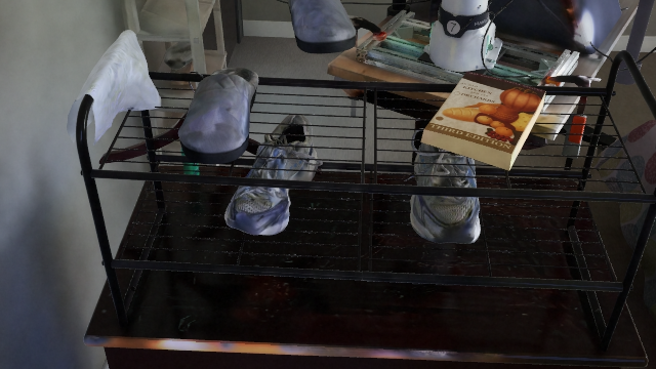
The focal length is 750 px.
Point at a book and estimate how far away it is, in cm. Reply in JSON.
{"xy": [492, 121], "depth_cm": 112.3}
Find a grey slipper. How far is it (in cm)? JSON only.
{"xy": [321, 26], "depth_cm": 118.2}
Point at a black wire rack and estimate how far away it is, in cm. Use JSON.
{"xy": [80, 134], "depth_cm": 101.8}
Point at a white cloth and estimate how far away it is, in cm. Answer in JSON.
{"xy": [109, 91], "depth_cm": 109.4}
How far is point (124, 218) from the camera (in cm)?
219.5
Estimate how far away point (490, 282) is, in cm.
113.9
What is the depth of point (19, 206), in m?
1.529
